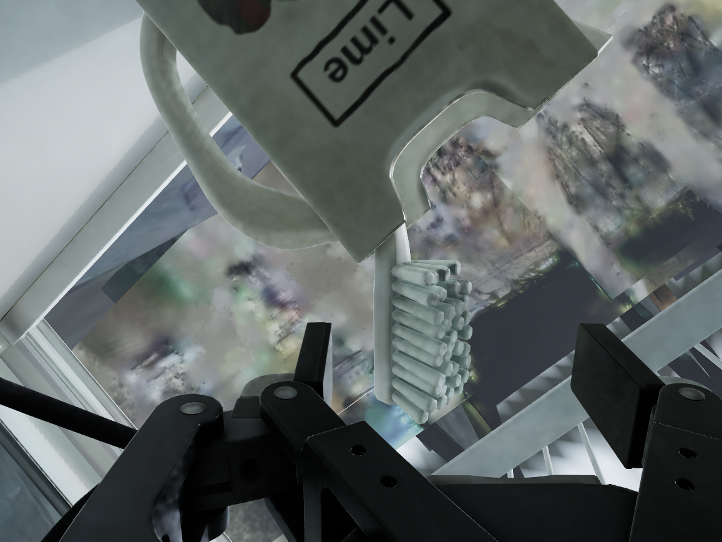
1. More than 380 mm between the camera and the brush located at column 407, row 313? (yes/no)
no
2. Measured from the camera, is the container located at column 435, row 57 farther than pixel column 20, row 417? (yes/no)
no
3. Could you estimate how far pixel column 628, row 536 is from the camera? Tell me briefly.
Estimated at 85 mm.
4. Tell me the distance between the camera and pixel column 21, row 176. Tell me briefly.
Estimated at 336 mm.
5. Looking at this photo, would you say pixel column 98, row 233 is nearer to the camera than pixel column 257, row 10? (yes/no)
no
6. Need the closer of pixel column 361, row 51 and pixel column 78, row 95 to the camera. Tell me briefly.
Looks like pixel column 361, row 51.
